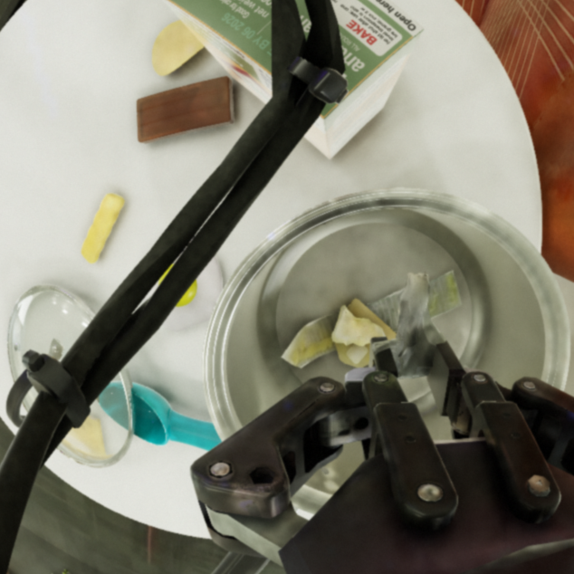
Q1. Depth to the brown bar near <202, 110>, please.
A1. 21.5cm.

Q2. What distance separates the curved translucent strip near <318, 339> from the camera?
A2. 24.3cm.

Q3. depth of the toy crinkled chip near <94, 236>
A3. 24.5cm.

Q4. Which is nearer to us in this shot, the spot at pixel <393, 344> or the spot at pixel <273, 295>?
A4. The spot at pixel <393, 344>.

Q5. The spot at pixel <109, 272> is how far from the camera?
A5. 26.1cm.

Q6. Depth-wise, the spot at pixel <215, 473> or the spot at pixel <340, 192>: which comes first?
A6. The spot at pixel <215, 473>.

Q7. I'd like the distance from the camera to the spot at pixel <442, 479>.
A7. 6.2cm.

